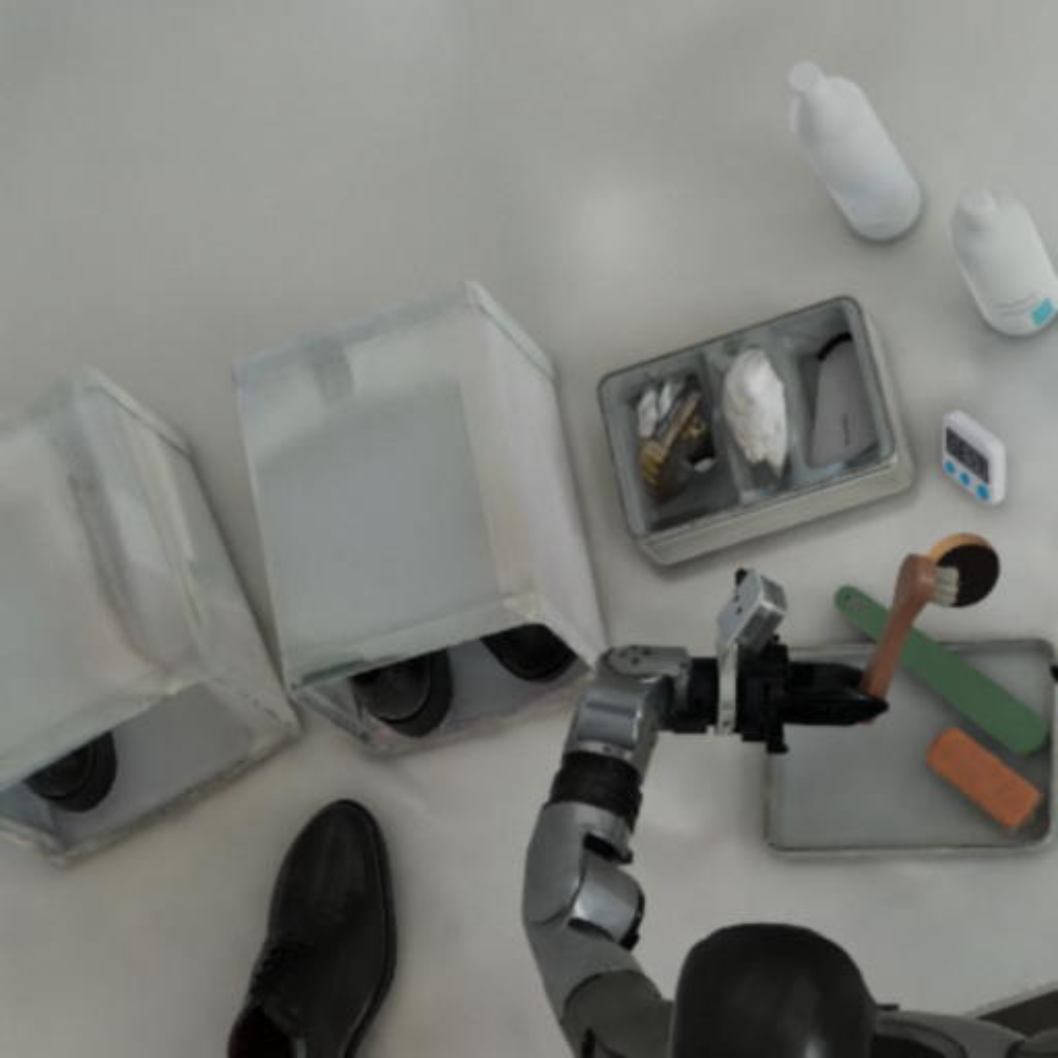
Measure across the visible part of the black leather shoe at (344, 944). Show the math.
True size: about 10.5 cm
Endpoints: (266, 921), (396, 960)
Size in the image = sqrt((396 - 266)^2 + (960 - 921)^2) = 136 px
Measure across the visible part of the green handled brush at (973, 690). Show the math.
True size: about 3.2 cm
Endpoints: (959, 710), (985, 675)
Size in the image = sqrt((985 - 959)^2 + (710 - 675)^2) = 44 px
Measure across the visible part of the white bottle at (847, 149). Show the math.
True size: about 6.0 cm
Endpoints: (815, 169), (883, 128)
Size in the image = sqrt((883 - 815)^2 + (169 - 128)^2) = 79 px
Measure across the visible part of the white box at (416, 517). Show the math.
True size: about 33.7 cm
Endpoints: (376, 310), (456, 725)
Size in the image = sqrt((456 - 376)^2 + (725 - 310)^2) = 423 px
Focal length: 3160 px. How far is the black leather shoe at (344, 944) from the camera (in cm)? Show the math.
Depth = focal length * true size / size in the image = 3160 * 10.5 / 136 = 244.0 cm
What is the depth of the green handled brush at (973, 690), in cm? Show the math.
Depth = focal length * true size / size in the image = 3160 * 3.2 / 44 = 229.8 cm
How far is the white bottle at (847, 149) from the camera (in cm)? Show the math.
Depth = focal length * true size / size in the image = 3160 * 6.0 / 79 = 240.0 cm
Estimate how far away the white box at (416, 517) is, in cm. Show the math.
Depth = focal length * true size / size in the image = 3160 * 33.7 / 423 = 251.8 cm
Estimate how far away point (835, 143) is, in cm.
235.9
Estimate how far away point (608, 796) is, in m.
2.16
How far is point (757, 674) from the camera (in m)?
2.23
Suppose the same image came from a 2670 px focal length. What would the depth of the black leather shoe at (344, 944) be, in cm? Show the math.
Depth = focal length * true size / size in the image = 2670 * 10.5 / 136 = 206.1 cm
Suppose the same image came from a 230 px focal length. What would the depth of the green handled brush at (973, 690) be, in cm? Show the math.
Depth = focal length * true size / size in the image = 230 * 3.2 / 44 = 16.7 cm
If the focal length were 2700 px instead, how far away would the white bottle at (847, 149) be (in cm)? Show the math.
Depth = focal length * true size / size in the image = 2700 * 6.0 / 79 = 205.1 cm
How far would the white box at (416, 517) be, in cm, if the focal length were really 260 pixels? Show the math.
Depth = focal length * true size / size in the image = 260 * 33.7 / 423 = 20.7 cm
